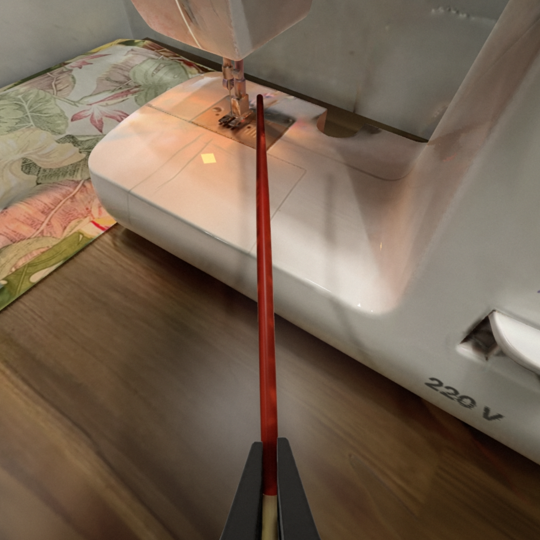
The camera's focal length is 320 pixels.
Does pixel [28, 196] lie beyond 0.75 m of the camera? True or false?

false

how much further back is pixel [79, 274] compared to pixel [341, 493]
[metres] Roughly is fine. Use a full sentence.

The depth of pixel [79, 274] exceeds that of pixel [341, 493] by 0.08 m.

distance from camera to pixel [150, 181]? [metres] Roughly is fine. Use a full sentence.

The distance between the lens and pixel [150, 181] is 0.22 m.

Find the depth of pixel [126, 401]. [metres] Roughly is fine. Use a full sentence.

The depth of pixel [126, 401] is 0.22 m.

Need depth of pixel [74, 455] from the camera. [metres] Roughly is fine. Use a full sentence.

Pixel [74, 455] lies at roughly 0.20 m from the camera.

